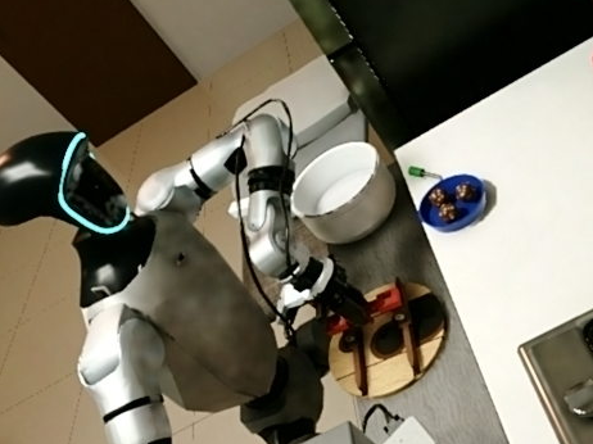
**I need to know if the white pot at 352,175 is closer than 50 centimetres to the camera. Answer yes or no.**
No.

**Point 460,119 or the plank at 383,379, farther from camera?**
point 460,119

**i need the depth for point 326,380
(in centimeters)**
201

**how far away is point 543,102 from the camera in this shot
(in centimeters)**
98

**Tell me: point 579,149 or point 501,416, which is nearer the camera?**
point 501,416

